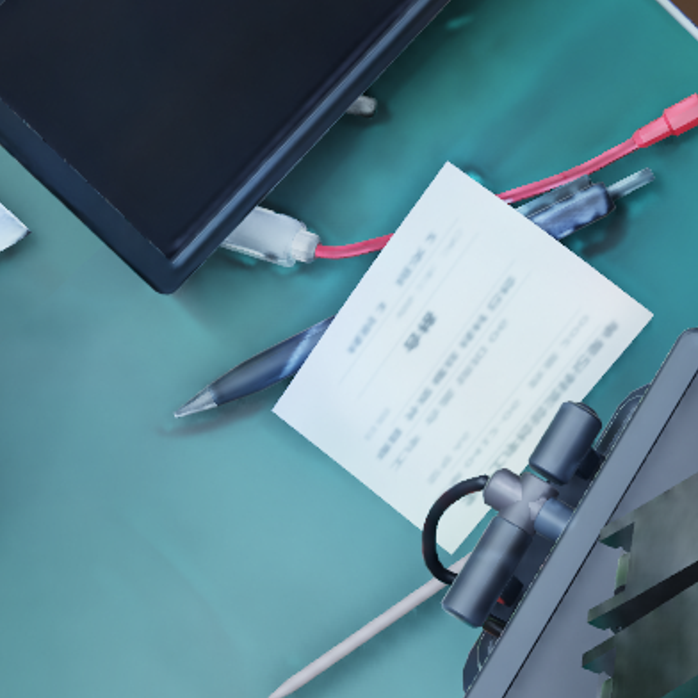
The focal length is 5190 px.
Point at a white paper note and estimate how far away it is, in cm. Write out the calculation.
Pixel: (472, 376)
Opposite edges: (363, 482), (551, 237)
Apparent size = √((551 - 363)² + (482 - 237)²) = 309 px
Actual size ≈ 8.4 cm
Depth = focal length · actual size / apparent size = 5190 · 8.4 / 309 = 141.1 cm
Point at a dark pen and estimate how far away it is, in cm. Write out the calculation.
Pixel: (244, 378)
Opposite edges: (174, 415), (318, 342)
Apparent size = √((318 - 174)² + (415 - 342)²) = 161 px
Actual size ≈ 4.5 cm
Depth = focal length · actual size / apparent size = 5190 · 4.5 / 161 = 145.1 cm
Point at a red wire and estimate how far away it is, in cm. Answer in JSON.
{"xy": [257, 241], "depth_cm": 143.2}
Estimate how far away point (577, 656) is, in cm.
126.0
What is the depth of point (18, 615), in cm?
142.7
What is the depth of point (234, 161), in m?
1.392
